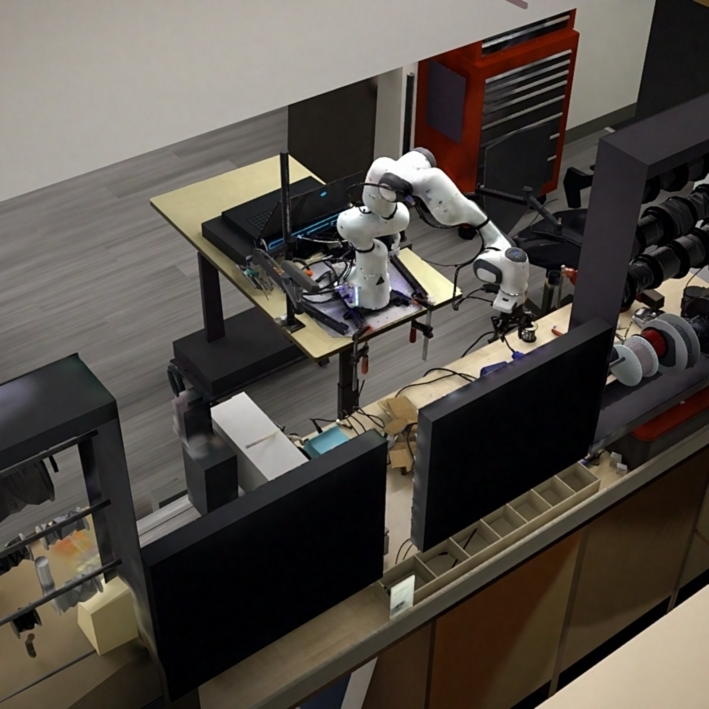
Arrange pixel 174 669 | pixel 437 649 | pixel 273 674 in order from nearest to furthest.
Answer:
pixel 174 669 → pixel 273 674 → pixel 437 649

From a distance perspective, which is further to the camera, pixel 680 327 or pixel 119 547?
pixel 680 327

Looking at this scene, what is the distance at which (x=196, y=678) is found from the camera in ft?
8.535

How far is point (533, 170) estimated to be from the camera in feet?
17.213

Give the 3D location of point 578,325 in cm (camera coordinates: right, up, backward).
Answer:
(58.9, 7.6, -303.2)

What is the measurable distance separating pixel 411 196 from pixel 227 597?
1.589m

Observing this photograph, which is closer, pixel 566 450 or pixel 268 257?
pixel 566 450

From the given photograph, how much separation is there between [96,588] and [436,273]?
7.538 ft

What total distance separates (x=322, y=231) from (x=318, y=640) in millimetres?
1900

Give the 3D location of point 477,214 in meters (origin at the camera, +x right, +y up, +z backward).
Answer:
(0.393, 0.448, -3.684)

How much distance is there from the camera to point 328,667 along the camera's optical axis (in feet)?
9.584

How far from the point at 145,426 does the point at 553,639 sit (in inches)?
82.97

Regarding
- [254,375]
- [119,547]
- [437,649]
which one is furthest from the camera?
[254,375]

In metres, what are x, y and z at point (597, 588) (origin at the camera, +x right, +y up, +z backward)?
(0.791, -0.760, -3.750)

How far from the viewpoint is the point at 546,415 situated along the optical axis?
2937mm

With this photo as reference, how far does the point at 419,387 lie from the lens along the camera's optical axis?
3.842 metres

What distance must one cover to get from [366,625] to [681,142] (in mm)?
1484

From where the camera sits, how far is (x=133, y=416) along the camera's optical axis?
16.656 feet

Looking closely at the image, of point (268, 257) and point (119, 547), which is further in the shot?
point (268, 257)

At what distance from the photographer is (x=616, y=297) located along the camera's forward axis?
2.868 m

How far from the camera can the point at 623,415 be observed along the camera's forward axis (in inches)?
130.90

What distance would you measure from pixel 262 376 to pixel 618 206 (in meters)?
2.674

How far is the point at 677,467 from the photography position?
11.896ft
